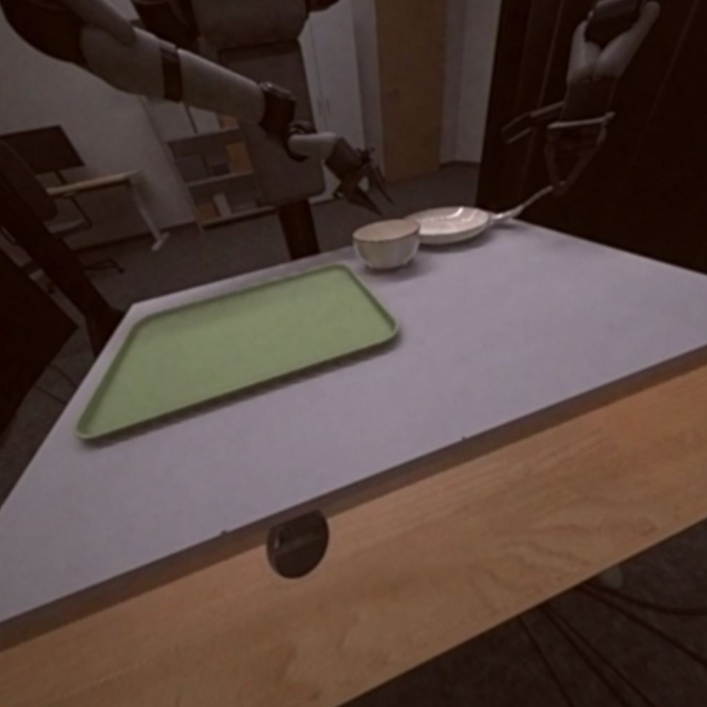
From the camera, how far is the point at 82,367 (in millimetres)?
1511

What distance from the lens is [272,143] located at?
1.662 feet

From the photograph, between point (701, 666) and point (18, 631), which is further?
point (701, 666)

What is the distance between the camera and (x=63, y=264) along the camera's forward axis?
109.2 cm

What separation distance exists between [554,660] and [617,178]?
1.646 m

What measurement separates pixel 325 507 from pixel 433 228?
0.569 metres

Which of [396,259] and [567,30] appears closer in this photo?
[396,259]

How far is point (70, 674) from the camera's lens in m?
0.172

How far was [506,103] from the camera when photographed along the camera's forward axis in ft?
3.939

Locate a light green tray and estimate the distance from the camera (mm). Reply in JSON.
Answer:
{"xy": [142, 373], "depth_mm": 360}

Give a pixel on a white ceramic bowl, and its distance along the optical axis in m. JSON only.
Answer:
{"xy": [381, 238], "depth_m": 0.533}

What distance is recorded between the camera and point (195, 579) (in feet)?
0.660

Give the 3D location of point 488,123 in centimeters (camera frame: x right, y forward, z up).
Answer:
(61.8, 127.2, 106.1)

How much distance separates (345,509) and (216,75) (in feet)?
1.966

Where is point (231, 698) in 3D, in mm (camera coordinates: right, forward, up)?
(-69, 157, -193)

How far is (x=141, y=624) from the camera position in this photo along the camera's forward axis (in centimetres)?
18.6

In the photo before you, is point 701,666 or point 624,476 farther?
point 701,666

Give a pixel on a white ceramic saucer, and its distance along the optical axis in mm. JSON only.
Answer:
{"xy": [453, 222], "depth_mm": 599}

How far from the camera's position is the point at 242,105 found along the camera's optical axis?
43.5cm

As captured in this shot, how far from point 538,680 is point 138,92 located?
1.161 metres
